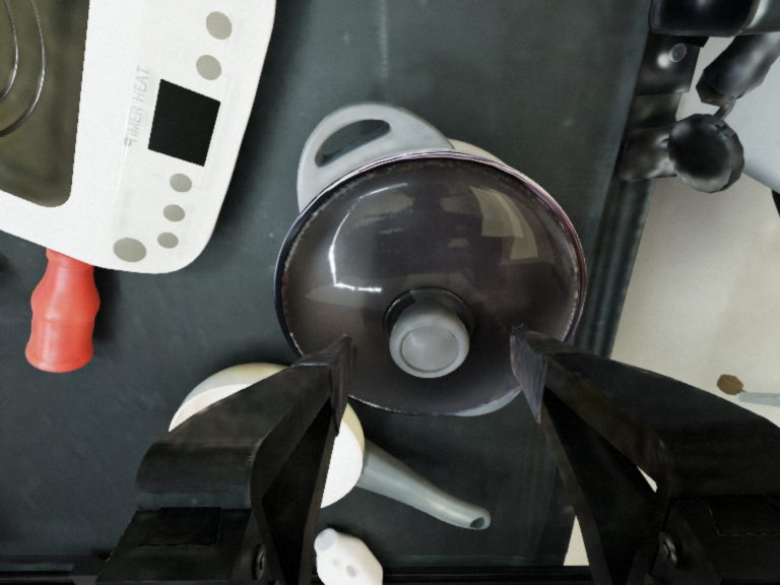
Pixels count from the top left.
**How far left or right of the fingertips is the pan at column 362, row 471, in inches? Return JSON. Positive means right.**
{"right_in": -1.3}

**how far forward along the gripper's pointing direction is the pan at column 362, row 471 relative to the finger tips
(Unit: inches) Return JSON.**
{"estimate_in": 2.2}

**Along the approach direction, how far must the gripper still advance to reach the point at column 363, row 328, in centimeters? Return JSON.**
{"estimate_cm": 1.0}

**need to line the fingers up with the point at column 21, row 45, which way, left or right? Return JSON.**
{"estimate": "left"}

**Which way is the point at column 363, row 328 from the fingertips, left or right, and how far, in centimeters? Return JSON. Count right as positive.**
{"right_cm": -2.4}

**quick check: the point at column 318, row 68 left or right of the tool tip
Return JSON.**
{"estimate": "left"}

